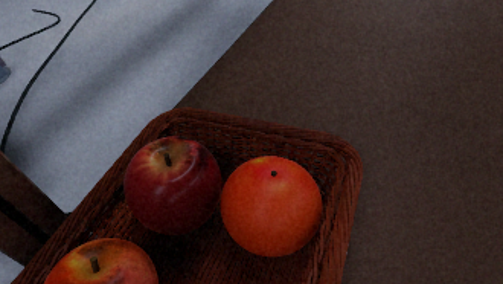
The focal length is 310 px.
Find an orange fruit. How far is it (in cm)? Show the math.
Pixel: (269, 197)
Opposite edges: (221, 206), (321, 206)
Size in the image = 321 − 221 = 100 px
Physical size ≈ 6.7 cm
Distance from the camera = focal length × physical size ÷ size in the image = 310 × 6.7 ÷ 100 = 20.8 cm
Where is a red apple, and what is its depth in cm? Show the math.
Pixel: (186, 197)
Opposite edges: (172, 135), (172, 235)
Size in the image = 235 − 135 = 100 px
Physical size ≈ 7.1 cm
Distance from the camera = focal length × physical size ÷ size in the image = 310 × 7.1 ÷ 100 = 22.0 cm
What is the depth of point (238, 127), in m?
0.275
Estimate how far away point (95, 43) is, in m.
0.556
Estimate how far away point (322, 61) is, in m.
0.408
